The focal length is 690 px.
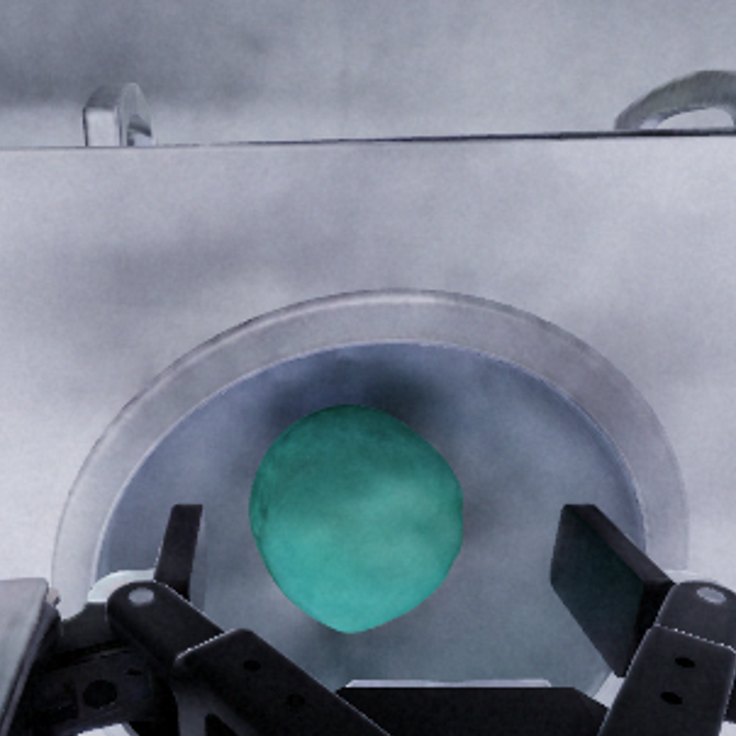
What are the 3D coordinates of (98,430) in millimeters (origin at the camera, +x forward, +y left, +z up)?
(150, 61, -14)

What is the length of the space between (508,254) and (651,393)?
0.048 meters

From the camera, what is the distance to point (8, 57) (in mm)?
509

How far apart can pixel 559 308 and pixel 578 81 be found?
47.2cm

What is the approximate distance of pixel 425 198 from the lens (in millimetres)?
150

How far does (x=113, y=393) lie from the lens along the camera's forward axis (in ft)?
0.486

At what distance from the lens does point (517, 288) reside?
158 mm

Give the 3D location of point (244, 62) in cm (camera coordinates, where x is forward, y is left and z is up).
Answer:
(53.8, 9.3, 20.9)

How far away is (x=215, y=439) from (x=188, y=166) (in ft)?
0.282

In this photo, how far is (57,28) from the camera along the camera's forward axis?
51.1 centimetres

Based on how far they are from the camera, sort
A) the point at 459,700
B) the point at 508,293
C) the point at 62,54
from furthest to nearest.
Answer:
1. the point at 62,54
2. the point at 508,293
3. the point at 459,700

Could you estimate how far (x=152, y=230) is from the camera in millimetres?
142

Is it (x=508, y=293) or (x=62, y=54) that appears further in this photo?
(x=62, y=54)

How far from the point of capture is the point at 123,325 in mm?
145

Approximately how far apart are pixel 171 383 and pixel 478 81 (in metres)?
0.480

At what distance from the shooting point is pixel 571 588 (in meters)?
0.156
